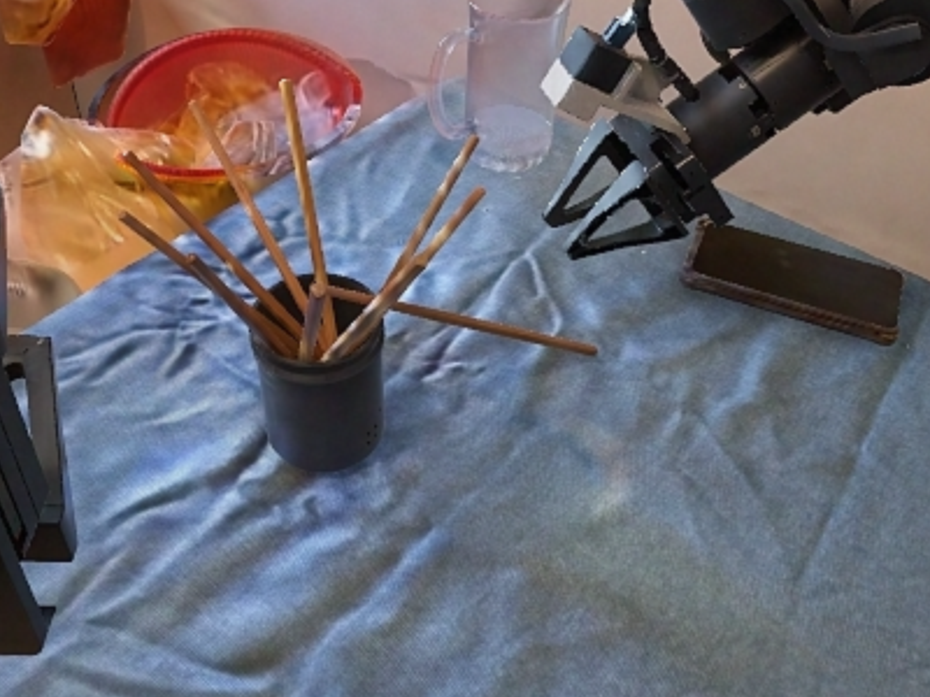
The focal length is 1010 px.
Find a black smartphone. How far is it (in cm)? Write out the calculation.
Location: (821, 293)
Edges: (690, 248), (899, 310)
Size in pixels = sqrt((899 - 690)^2 + (310 - 248)^2) = 218 px
Real size ≈ 15.9 cm
Distance = focal length * real size / size in pixels = 1010 * 15.9 / 218 = 73.7 cm
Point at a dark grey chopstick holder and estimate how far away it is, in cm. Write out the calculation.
Location: (328, 410)
Edges: (263, 404), (383, 393)
Size in pixels = sqrt((383 - 263)^2 + (404 - 393)^2) = 121 px
Real size ≈ 7.3 cm
Distance = focal length * real size / size in pixels = 1010 * 7.3 / 121 = 60.9 cm
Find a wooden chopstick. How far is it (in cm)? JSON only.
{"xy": [496, 331], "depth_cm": 66.5}
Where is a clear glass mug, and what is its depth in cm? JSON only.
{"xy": [510, 115], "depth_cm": 86.3}
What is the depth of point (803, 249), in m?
0.807
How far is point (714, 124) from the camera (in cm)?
62.7
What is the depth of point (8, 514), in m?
0.244
